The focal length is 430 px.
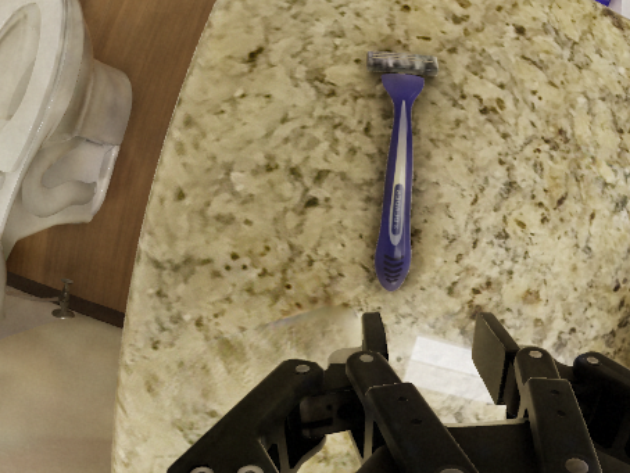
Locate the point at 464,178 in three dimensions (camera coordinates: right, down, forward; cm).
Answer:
(7.9, -3.3, 21.8)

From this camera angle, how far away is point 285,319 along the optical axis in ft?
0.742

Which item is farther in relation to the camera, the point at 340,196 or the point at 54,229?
the point at 54,229

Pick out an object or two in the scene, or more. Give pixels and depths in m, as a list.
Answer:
- blue razor (390, 265): 0.210 m

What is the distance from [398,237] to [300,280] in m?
0.057

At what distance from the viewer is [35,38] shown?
82.6 cm

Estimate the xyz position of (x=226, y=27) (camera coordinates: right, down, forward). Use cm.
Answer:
(-5.3, -12.4, 22.9)

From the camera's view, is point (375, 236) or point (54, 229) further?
point (54, 229)

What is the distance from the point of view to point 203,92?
23.0 centimetres

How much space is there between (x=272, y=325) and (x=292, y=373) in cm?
11.6

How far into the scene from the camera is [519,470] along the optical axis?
0.069 meters

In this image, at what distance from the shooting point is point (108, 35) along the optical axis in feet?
3.636

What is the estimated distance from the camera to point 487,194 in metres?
0.217

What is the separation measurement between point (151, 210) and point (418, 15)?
18.7 centimetres

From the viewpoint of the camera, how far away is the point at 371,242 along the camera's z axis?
0.222m

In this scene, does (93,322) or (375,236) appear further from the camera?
(93,322)

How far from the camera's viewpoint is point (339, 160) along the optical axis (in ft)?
0.734
